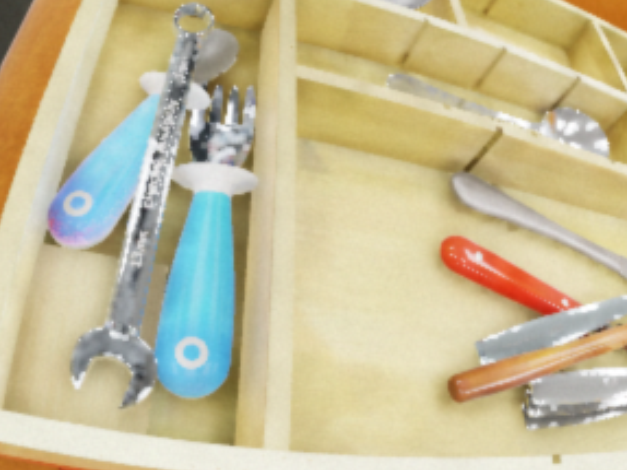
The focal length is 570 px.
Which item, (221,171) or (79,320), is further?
(221,171)

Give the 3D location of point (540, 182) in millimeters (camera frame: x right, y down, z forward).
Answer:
(117, -26, 278)

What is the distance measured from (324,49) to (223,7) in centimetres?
5.6

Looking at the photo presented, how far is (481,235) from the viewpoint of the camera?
259 mm

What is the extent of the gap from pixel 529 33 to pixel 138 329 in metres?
0.337

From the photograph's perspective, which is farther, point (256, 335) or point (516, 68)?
point (516, 68)

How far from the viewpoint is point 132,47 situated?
0.242 m

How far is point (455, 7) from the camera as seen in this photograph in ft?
0.952

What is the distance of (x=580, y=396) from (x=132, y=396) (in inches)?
6.87

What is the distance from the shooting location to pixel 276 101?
20.9 cm

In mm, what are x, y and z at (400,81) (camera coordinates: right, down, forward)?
(46, -79, 289)

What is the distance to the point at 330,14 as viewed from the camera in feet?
0.876

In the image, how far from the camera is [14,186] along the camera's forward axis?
15.4cm

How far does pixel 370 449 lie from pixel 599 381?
0.107 metres

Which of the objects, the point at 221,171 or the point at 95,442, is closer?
the point at 95,442

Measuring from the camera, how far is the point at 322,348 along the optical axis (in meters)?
0.203

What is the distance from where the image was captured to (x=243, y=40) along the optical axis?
268 mm
